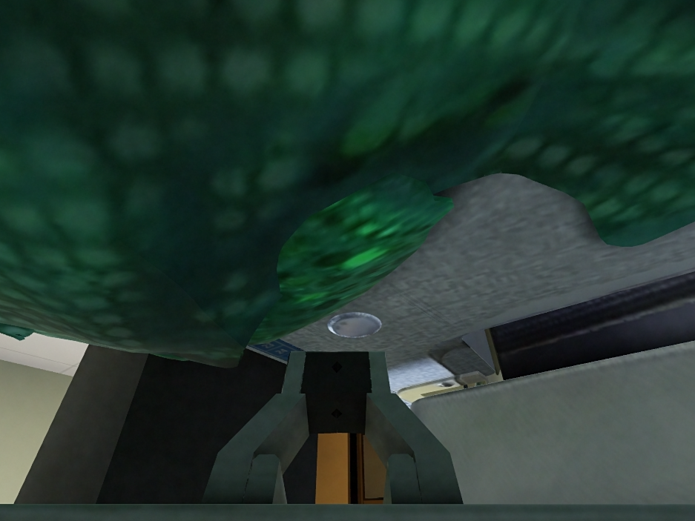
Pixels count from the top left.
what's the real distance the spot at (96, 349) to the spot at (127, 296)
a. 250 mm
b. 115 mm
a. 250 mm

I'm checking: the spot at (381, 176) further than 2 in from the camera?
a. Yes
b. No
a. Yes

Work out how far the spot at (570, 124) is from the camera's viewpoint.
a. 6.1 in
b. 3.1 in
b. 3.1 in

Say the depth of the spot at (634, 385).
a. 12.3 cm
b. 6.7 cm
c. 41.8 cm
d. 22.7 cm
a. 12.3 cm

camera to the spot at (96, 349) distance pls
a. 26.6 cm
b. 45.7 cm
a. 26.6 cm

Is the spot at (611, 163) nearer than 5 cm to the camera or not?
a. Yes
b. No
b. No

